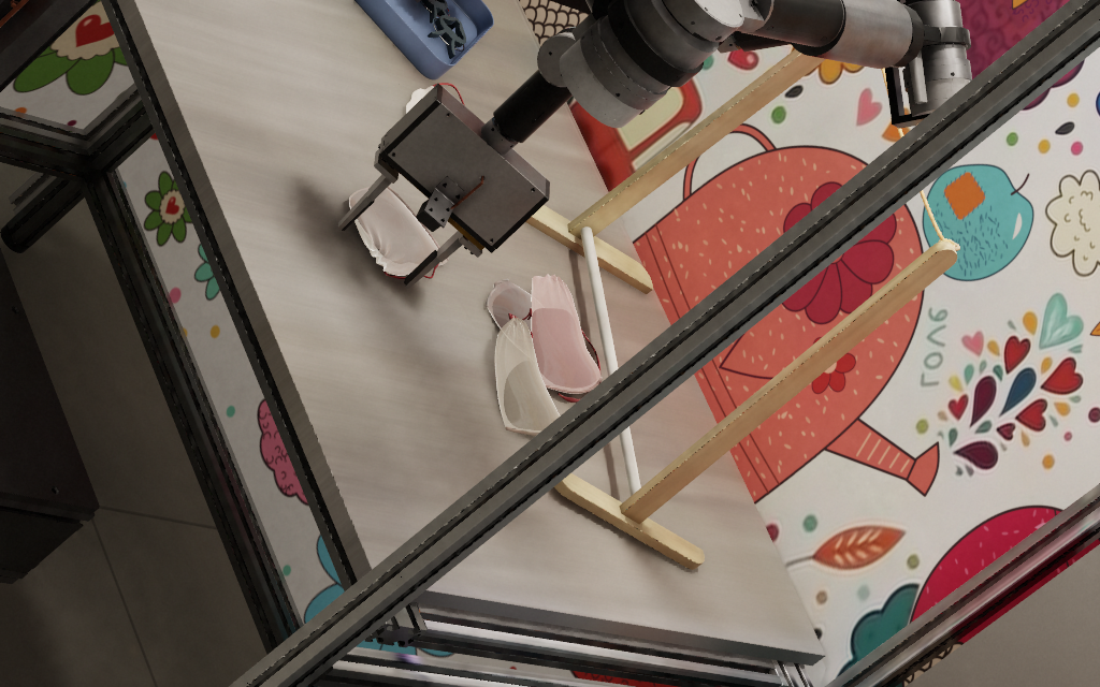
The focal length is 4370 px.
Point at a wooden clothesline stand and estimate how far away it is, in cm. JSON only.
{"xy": [632, 522], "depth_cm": 439.8}
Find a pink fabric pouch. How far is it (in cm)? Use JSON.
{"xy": [576, 365], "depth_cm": 449.8}
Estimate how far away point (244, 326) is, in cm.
419.4
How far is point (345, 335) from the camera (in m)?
4.24
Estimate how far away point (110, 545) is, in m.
5.12
